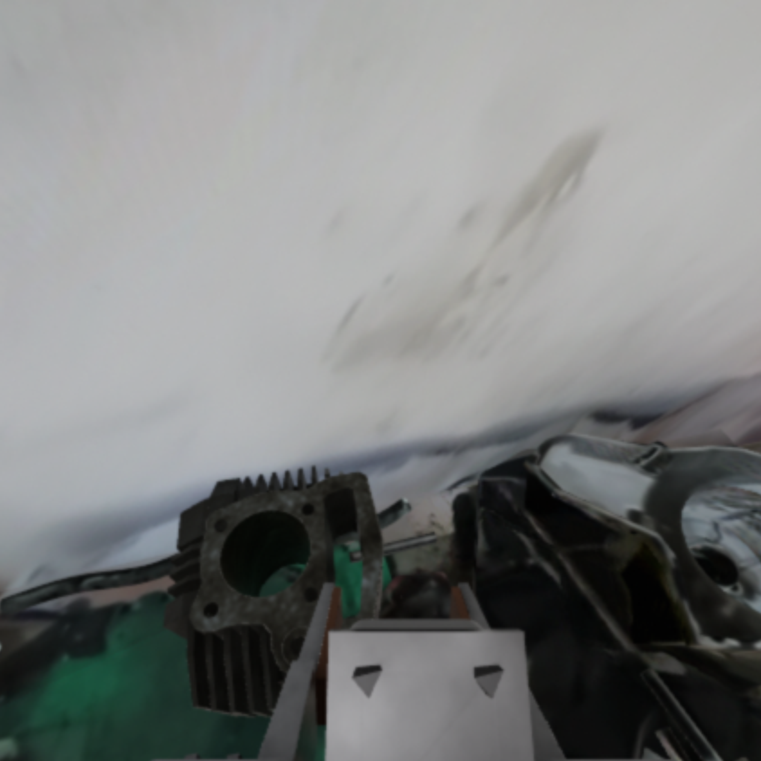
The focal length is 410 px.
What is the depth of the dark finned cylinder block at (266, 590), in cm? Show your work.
Real size ~ 12.9 cm
Opposite edges: (169, 586), (382, 595)
Size in the image = sqrt((382 - 169)**2 + (595 - 586)**2) = 213 px
Distance = focal length * real size / size in the image = 410 * 12.9 / 213 = 24.8 cm
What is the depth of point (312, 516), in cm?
26.5
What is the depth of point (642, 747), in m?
0.24
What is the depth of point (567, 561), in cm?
30.2
